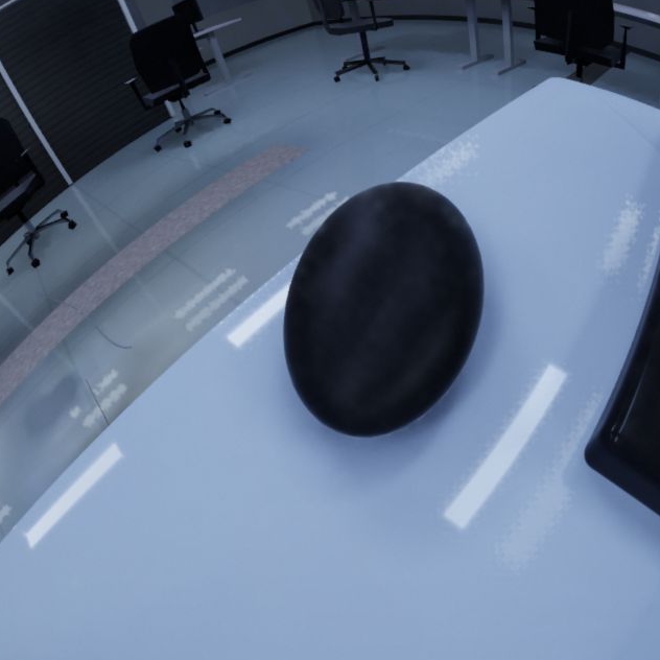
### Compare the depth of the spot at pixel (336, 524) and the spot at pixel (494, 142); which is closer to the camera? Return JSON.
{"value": "spot at pixel (336, 524)"}

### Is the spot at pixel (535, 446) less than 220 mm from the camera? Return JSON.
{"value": true}

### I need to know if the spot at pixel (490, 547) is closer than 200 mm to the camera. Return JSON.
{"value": true}

